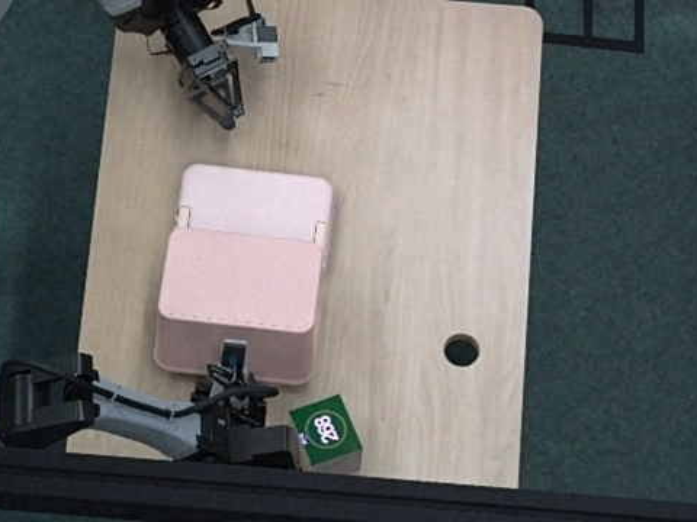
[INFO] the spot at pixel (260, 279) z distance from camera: 4.25 m
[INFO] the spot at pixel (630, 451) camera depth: 4.96 m
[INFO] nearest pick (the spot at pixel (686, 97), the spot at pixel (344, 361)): the spot at pixel (344, 361)
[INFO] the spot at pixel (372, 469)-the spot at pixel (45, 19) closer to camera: the spot at pixel (372, 469)
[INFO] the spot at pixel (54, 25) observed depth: 5.25 m
